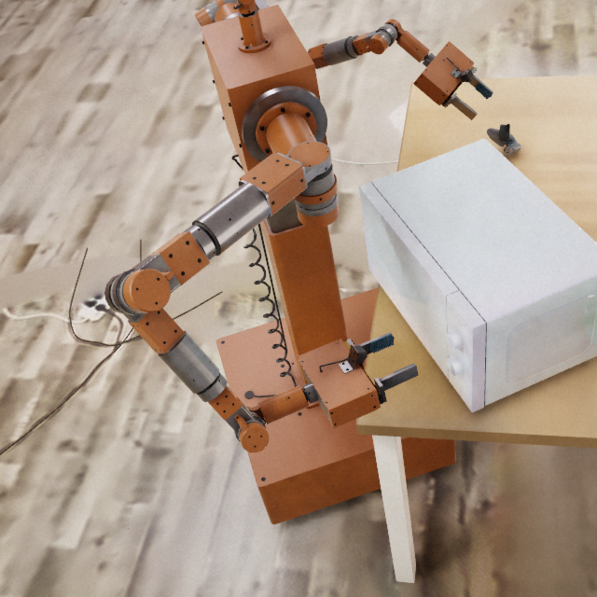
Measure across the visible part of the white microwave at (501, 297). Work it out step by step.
Real span ~ 51.5 cm
Endpoints: (437, 156), (540, 381)
Span in pixels = sqrt((540 - 437)**2 + (381 - 156)**2) = 247 px
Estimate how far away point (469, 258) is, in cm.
153.2
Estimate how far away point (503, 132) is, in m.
2.09
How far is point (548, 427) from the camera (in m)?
1.56
